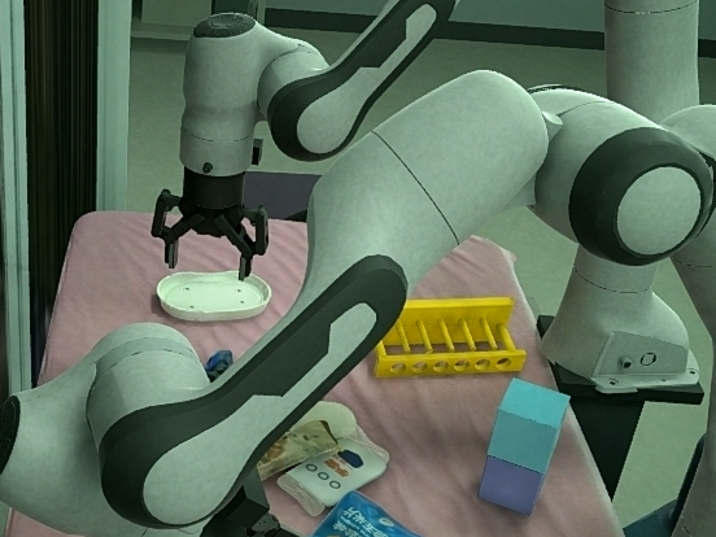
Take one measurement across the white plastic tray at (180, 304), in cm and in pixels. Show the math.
True size ≈ 16.4 cm
Edge pixels: (159, 297), (270, 294)
Size in pixels = √((270 − 159)² + (297 − 294)²) = 111 px
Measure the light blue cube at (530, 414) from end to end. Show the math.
True size ≈ 9.7 cm
Edge pixels: (514, 464), (540, 386)
Size in pixels = √((540 − 514)² + (464 − 386)²) = 82 px
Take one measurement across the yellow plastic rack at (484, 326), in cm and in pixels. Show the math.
True size ≈ 10.5 cm
Edge pixels: (447, 299), (450, 373)
Size in pixels = √((450 − 447)² + (373 − 299)²) = 74 px
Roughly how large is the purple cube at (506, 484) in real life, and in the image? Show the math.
True size ≈ 6.8 cm
Edge pixels: (482, 476), (537, 495)
Size in pixels = √((537 − 482)² + (495 − 476)²) = 58 px
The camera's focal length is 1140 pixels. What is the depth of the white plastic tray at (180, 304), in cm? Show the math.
Distance = focal length × true size ÷ size in pixels = 1140 × 16.4 ÷ 111 = 168.4 cm
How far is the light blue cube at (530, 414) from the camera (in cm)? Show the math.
Distance = focal length × true size ÷ size in pixels = 1140 × 9.7 ÷ 82 = 134.9 cm
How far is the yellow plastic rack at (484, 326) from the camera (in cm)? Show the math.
Distance = focal length × true size ÷ size in pixels = 1140 × 10.5 ÷ 74 = 161.8 cm
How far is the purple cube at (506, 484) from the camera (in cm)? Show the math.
Distance = focal length × true size ÷ size in pixels = 1140 × 6.8 ÷ 58 = 133.7 cm
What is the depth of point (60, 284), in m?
1.69
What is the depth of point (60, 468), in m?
0.84
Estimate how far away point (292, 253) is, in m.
1.83
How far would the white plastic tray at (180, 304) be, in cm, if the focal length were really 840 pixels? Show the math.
Distance = focal length × true size ÷ size in pixels = 840 × 16.4 ÷ 111 = 124.1 cm
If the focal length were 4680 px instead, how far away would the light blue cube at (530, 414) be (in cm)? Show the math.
Distance = focal length × true size ÷ size in pixels = 4680 × 9.7 ÷ 82 = 553.6 cm
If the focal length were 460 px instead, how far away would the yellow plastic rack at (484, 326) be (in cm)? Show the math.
Distance = focal length × true size ÷ size in pixels = 460 × 10.5 ÷ 74 = 65.3 cm
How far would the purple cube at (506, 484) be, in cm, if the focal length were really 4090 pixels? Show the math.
Distance = focal length × true size ÷ size in pixels = 4090 × 6.8 ÷ 58 = 479.5 cm
